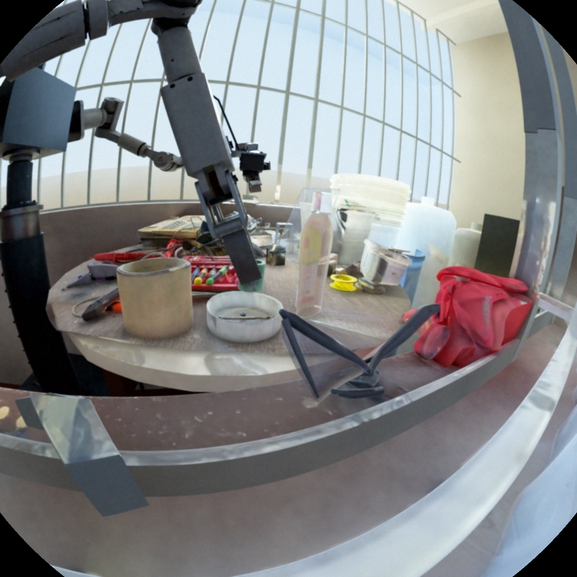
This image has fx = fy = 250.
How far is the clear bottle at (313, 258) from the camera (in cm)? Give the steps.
Physical span ≈ 13.9 cm
Endpoints: (306, 317), (319, 213)
Apparent span = √((319 - 306)² + (317 - 213)²) = 105 px
Distance from the camera = focal length · physical span / apparent span = 250 · 13.9 / 105 = 33.1 cm
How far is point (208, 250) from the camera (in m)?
0.610
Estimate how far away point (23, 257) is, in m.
0.386
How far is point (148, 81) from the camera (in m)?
0.700
